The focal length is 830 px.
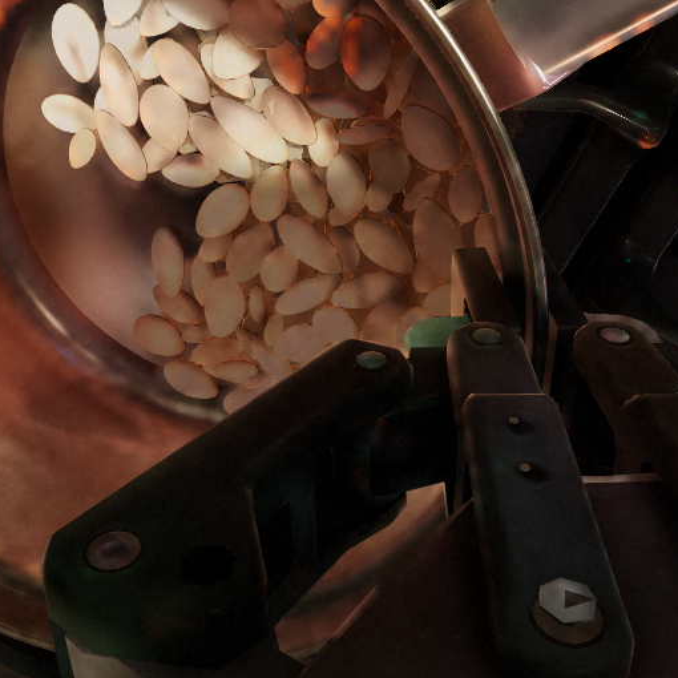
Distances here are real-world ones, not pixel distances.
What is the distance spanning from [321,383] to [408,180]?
11.4 centimetres

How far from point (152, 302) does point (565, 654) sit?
0.211 metres

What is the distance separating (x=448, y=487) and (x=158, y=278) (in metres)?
0.150

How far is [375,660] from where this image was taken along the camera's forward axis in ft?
0.255

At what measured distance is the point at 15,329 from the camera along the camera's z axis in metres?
0.263

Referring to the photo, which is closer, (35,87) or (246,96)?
(246,96)

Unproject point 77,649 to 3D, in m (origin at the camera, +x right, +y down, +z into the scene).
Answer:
(-0.026, 0.031, 0.087)

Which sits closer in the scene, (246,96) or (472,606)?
(472,606)

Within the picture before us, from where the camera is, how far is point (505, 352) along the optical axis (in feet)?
0.399

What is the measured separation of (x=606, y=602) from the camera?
7.5cm

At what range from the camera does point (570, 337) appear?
0.134 meters

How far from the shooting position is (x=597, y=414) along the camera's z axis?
0.127 m

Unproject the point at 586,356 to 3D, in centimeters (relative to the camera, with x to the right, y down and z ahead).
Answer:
(3.7, 0.3, 12.2)

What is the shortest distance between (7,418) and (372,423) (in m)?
0.160

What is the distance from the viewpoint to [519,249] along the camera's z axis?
0.468 feet

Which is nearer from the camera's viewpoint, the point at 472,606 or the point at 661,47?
the point at 472,606

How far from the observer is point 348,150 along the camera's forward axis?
0.217 m
